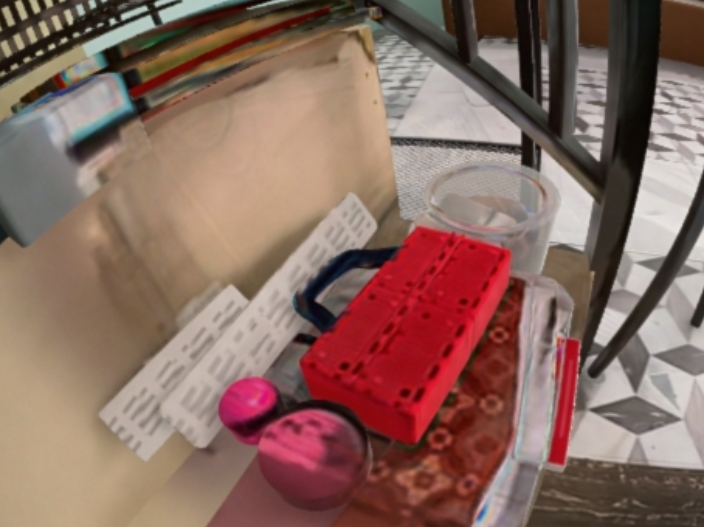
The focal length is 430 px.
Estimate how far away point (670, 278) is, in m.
0.41
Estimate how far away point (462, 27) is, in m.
0.35
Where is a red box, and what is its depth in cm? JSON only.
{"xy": [407, 310], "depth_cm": 33.3}
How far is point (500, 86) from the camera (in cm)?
37.8
